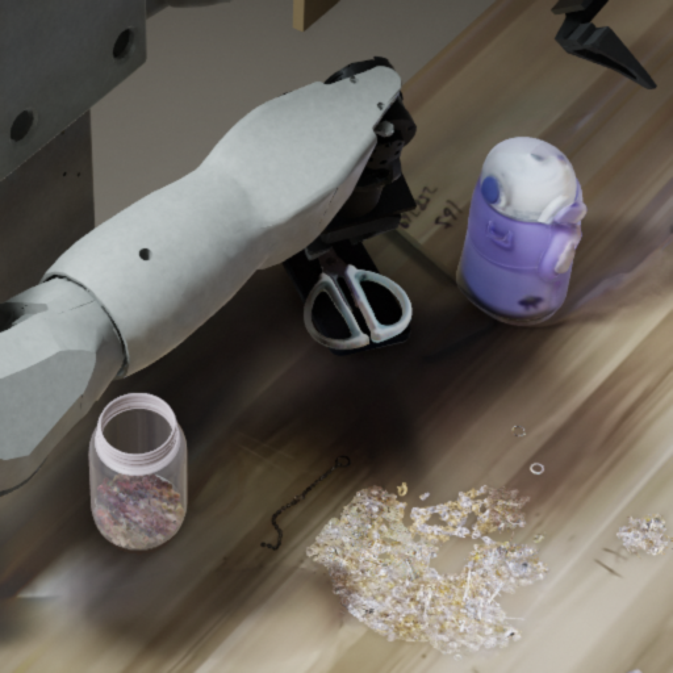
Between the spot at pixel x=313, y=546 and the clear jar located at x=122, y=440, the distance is 0.2 metres.
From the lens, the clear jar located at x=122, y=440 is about 2.0 metres away.
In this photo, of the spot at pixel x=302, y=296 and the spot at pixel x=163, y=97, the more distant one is the spot at pixel x=163, y=97.
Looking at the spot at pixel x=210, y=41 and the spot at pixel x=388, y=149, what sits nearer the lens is the spot at pixel x=388, y=149.
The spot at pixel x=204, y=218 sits 1.9 metres from the camera.
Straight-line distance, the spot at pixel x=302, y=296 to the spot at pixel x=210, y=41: 1.5 metres.
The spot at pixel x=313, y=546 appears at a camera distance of 2.0 metres.
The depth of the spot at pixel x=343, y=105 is 2.0 metres.
